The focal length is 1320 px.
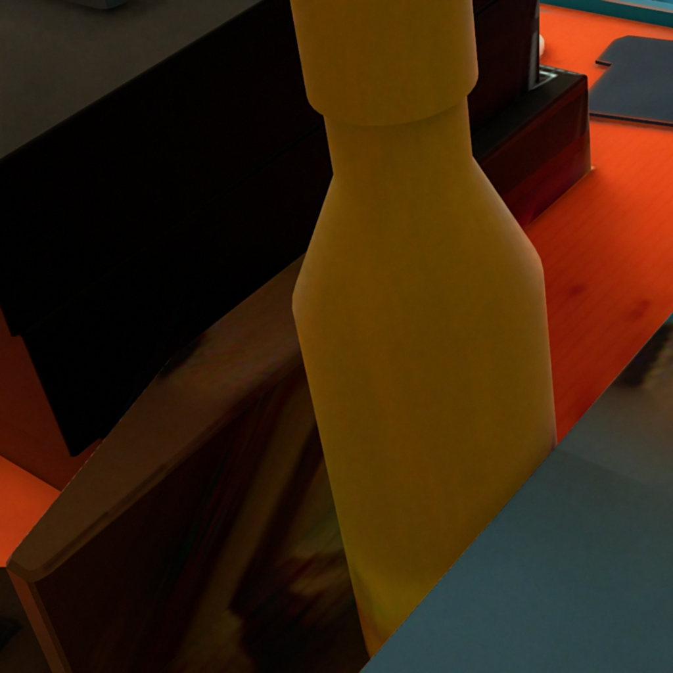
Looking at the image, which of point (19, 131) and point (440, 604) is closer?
point (440, 604)

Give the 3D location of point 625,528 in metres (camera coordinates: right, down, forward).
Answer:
(0.045, 0.030, 0.206)

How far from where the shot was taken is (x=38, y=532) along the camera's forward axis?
0.829 feet

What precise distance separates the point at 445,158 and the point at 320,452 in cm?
11.7

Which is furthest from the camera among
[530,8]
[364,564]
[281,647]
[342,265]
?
[530,8]

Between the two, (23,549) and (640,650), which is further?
(23,549)

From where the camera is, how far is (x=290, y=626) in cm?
28.6

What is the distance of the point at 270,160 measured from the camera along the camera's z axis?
1.027 ft

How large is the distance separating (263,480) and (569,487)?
0.091 meters

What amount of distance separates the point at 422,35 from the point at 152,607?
0.465ft

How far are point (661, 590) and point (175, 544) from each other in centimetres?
11.1

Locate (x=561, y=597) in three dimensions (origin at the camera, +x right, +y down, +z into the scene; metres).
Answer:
(0.034, 0.039, 0.197)

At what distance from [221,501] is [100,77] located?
0.303ft

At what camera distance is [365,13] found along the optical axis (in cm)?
17.9

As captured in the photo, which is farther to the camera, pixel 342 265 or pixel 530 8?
pixel 530 8

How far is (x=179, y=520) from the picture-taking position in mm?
270

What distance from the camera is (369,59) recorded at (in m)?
0.183

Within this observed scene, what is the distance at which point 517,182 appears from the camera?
384 millimetres

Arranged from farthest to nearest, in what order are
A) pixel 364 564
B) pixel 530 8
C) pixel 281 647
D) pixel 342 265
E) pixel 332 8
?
pixel 530 8, pixel 281 647, pixel 364 564, pixel 342 265, pixel 332 8

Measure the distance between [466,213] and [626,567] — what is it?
0.059m

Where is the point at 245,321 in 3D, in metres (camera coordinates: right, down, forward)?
(-0.020, -0.003, 0.296)

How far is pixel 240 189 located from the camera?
12.12 inches

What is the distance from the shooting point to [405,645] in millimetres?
194
